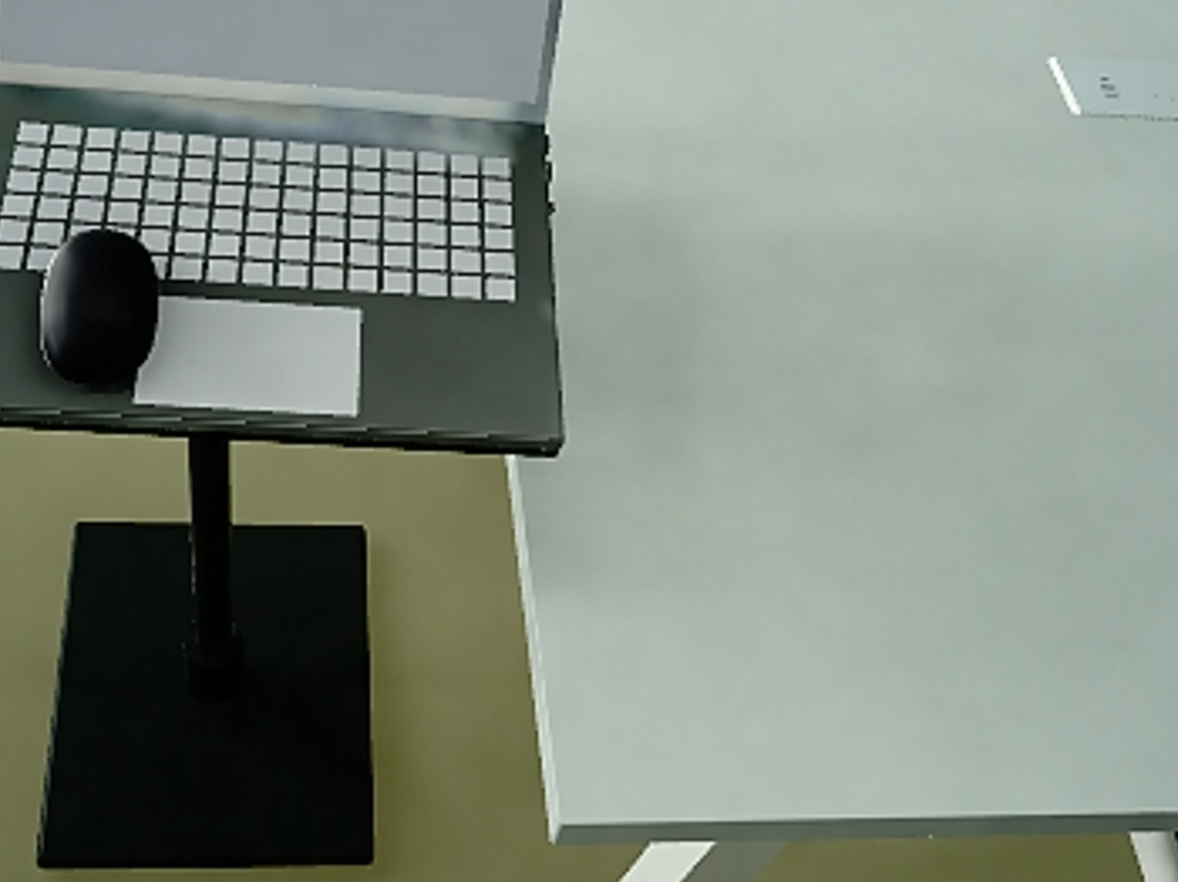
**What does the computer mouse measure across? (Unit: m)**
0.056 meters

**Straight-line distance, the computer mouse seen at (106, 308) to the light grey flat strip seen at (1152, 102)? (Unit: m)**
0.849 meters

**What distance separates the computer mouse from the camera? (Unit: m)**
0.770 meters

